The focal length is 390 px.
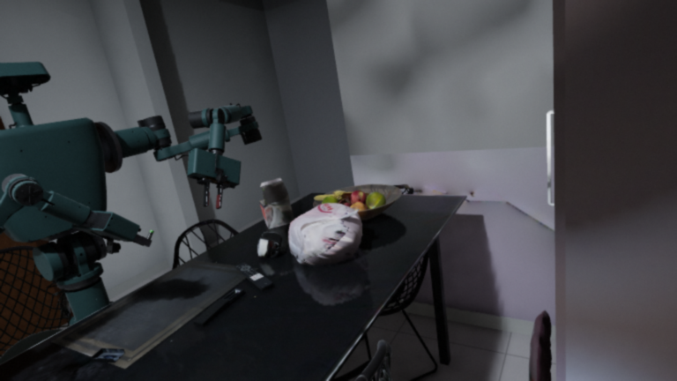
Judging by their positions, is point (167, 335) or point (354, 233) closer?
point (167, 335)

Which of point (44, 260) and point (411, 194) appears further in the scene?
point (411, 194)

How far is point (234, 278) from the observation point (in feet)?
3.882

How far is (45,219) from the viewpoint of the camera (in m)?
1.049

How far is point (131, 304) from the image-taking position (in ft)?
3.682

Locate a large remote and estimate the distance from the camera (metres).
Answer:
[268, 284], 1.082 metres

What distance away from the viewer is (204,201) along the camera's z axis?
1.096 meters

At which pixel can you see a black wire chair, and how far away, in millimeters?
(426,257), 1632 millimeters

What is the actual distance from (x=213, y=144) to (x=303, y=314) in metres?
0.562

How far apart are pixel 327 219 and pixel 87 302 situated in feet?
2.536

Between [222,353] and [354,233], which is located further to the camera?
[354,233]

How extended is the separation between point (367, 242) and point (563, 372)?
64.3cm

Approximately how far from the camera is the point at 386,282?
1020 mm

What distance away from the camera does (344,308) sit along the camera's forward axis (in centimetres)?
93.6

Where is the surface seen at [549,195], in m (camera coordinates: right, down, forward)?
(0.480, 0.011, 0.876)

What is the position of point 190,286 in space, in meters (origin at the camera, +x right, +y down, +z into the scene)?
(-0.451, 0.292, 1.178)

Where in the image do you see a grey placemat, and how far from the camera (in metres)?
(150, 306), 1.094 metres

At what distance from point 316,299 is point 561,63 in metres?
0.744

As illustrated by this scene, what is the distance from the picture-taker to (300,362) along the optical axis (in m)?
0.775

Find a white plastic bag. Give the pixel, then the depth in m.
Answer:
(327, 222), 1.156 m

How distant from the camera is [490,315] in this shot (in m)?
1.891
